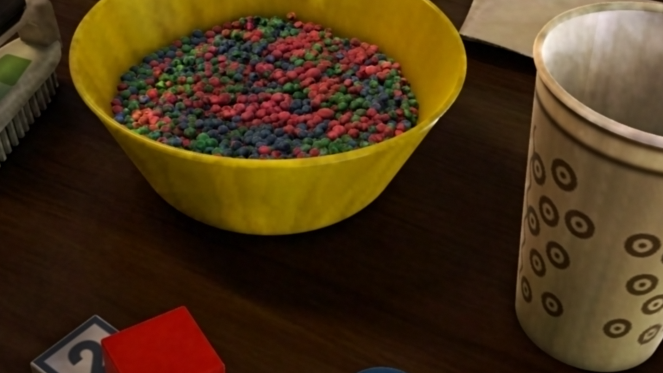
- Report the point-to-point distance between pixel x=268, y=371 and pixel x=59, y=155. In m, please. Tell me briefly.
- About 0.17m, straight-line.
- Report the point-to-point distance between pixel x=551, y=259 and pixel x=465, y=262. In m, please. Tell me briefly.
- About 0.07m, straight-line.
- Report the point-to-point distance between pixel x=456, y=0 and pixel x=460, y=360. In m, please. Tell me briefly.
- About 0.29m, straight-line.
